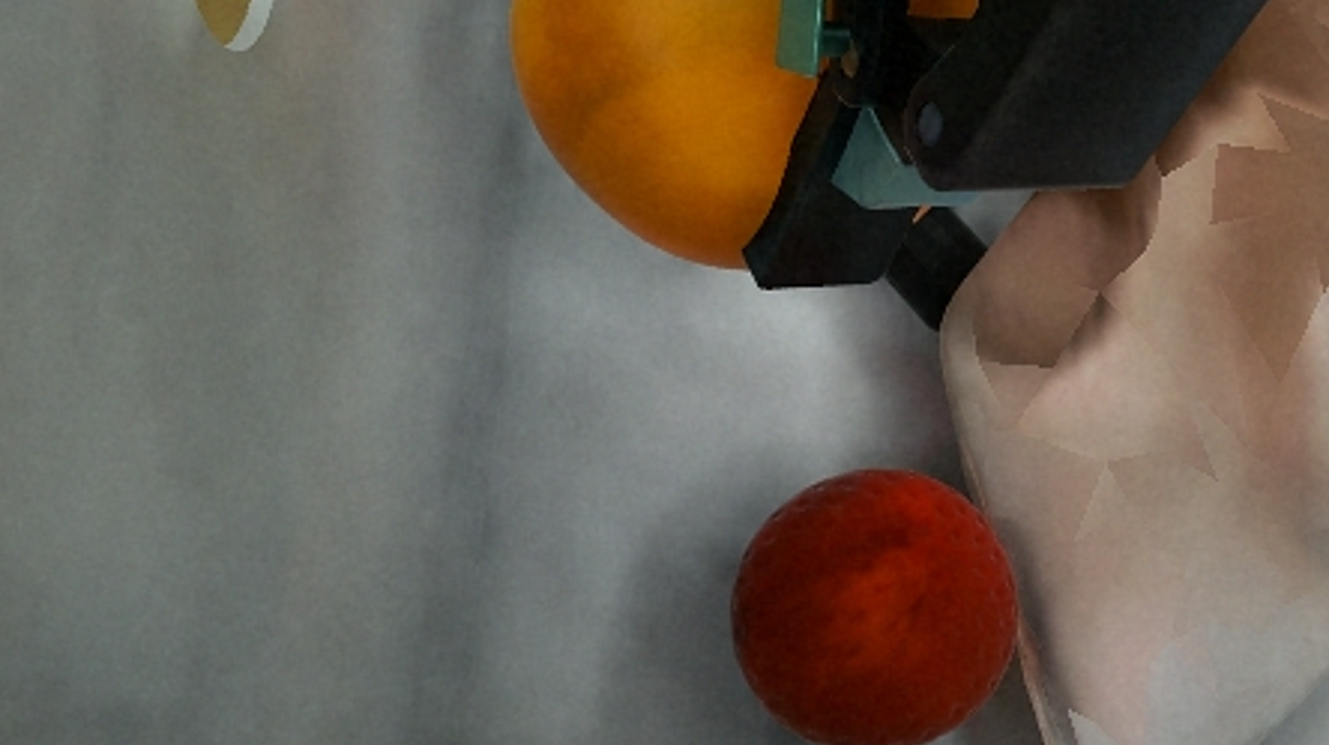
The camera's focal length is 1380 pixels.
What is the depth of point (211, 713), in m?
0.155
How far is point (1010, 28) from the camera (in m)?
0.142
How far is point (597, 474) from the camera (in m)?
0.257
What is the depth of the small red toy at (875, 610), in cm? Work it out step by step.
True size ≈ 4.4 cm
Endpoints: (731, 610), (1017, 610)
Size in the image = 1017 - 731 = 286 px
Depth = focal length × true size / size in the image = 1380 × 4.4 / 286 = 21.2 cm
